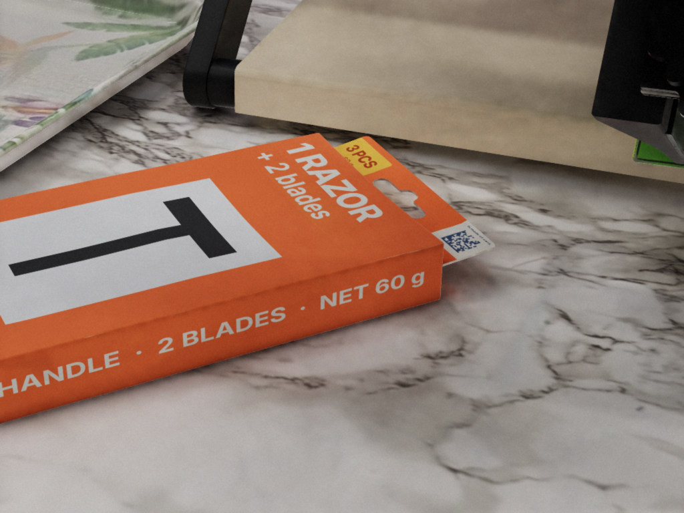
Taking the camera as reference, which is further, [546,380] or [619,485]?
[546,380]

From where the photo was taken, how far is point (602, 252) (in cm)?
49.3

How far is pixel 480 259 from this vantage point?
0.486 m

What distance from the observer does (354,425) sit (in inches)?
15.67

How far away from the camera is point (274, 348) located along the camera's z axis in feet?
1.419

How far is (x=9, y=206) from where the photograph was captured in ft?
1.519

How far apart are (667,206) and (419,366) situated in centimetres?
16.0

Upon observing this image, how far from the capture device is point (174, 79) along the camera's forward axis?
627 mm

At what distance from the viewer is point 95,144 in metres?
0.564

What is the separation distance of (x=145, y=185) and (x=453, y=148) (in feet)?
0.506

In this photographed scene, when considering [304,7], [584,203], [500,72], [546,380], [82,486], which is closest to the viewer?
[82,486]

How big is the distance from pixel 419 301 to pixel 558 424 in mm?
77

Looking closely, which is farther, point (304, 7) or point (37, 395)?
point (304, 7)

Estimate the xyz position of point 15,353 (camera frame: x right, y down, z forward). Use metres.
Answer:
(-0.100, 0.030, 0.385)

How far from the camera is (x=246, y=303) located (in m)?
0.417

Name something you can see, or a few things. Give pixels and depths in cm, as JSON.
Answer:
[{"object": "orange shaving razor box", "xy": [173, 246], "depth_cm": 44.2}]

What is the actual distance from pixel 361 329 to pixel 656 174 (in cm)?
16.5

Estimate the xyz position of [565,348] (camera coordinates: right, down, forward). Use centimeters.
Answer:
(7.7, 3.2, 43.6)
